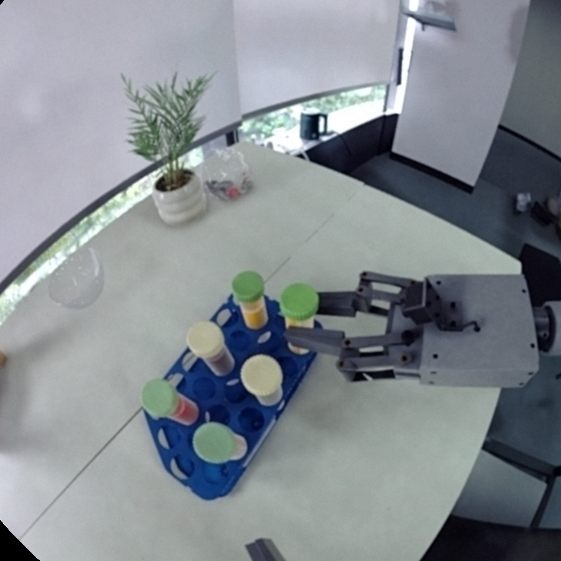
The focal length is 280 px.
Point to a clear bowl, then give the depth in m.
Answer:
[86, 279], 0.448 m

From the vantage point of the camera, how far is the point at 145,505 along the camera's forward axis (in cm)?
23.4

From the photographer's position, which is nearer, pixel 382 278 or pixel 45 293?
pixel 382 278

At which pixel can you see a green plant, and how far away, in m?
[181, 202], 0.478 m

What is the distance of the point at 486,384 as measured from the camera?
0.535 feet

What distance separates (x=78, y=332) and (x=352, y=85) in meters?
1.78

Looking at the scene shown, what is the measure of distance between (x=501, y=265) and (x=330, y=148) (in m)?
1.46

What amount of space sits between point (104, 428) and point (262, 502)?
23.0 cm

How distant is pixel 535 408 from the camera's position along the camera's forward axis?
0.83m

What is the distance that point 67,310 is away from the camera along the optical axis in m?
0.41

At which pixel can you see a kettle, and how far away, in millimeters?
(312, 115), 1371 millimeters

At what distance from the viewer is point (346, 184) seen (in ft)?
1.92

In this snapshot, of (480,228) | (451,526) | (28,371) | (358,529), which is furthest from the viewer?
(480,228)

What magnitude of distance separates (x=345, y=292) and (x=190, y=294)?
26.4cm

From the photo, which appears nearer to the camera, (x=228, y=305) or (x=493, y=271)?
(x=228, y=305)

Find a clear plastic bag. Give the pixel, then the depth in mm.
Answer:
[222,188], 559 mm

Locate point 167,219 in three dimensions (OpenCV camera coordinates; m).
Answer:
(-0.226, -0.117, 0.506)

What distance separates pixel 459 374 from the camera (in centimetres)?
16.3

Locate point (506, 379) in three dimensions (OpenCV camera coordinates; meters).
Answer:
(0.167, 0.079, 0.148)

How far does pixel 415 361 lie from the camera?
0.18 m

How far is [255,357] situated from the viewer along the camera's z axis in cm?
23.2
